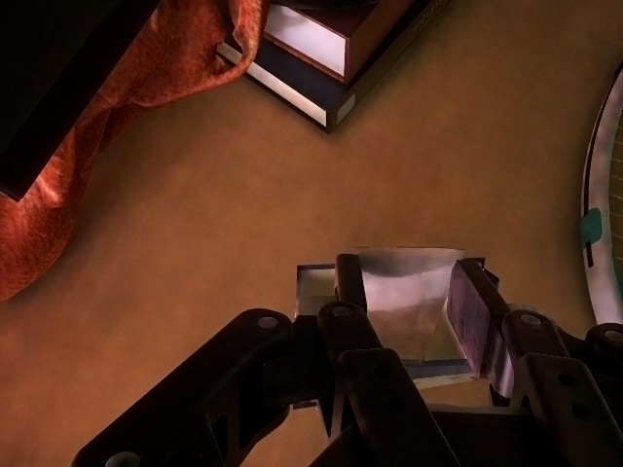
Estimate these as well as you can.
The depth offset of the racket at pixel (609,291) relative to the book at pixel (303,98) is -5 cm.
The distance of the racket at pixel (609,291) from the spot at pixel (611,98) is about 13 cm.
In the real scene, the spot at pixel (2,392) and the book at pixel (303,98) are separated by 26 cm, point to point.
